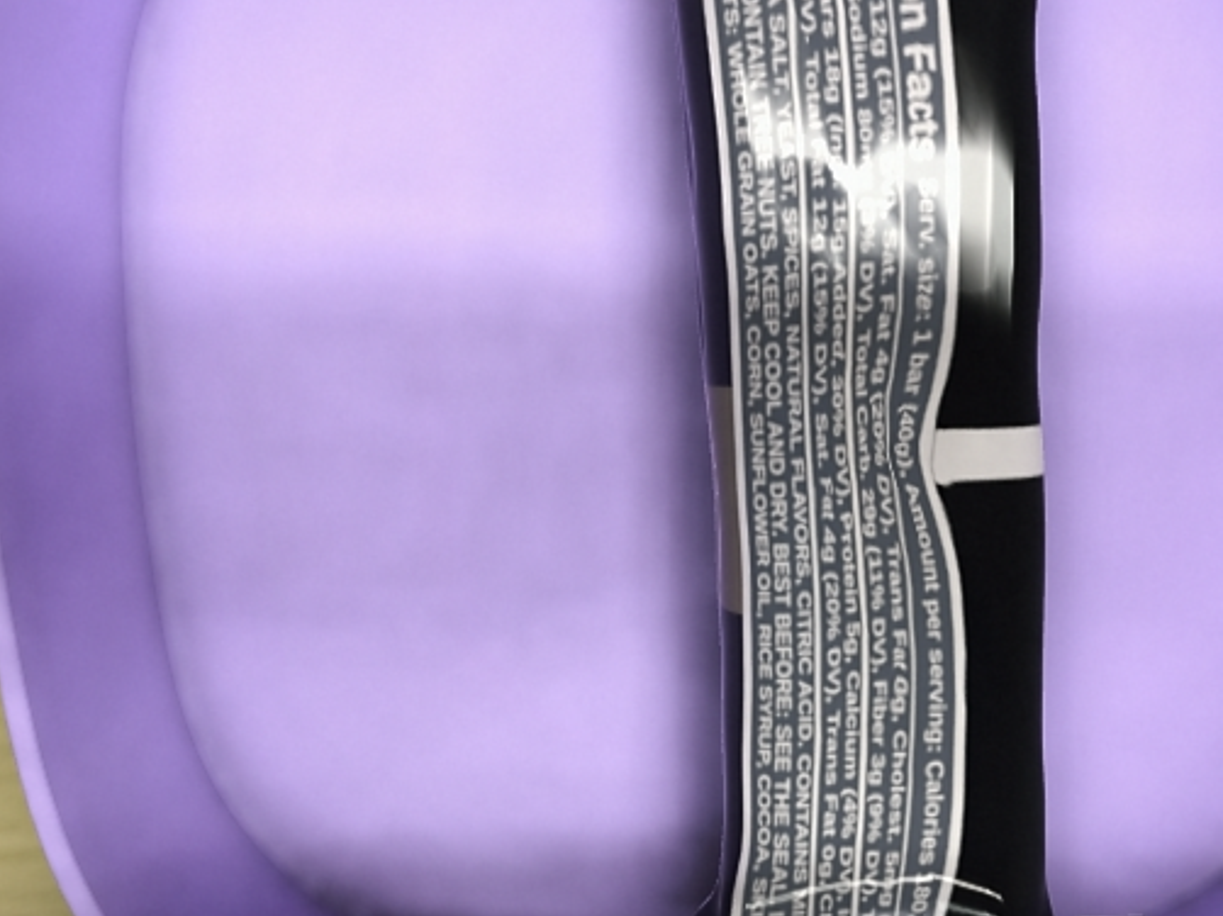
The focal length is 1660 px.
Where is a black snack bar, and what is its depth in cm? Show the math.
Pixel: (907, 697)
Opposite edges: (716, 548), (1045, 548)
Apparent size = 1045 - 716 = 329 px
Real size ≈ 3.6 cm
Distance = focal length × real size / apparent size = 1660 × 3.6 / 329 = 18.2 cm
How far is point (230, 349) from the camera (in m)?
0.20
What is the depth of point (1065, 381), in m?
0.20
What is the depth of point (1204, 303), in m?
0.20
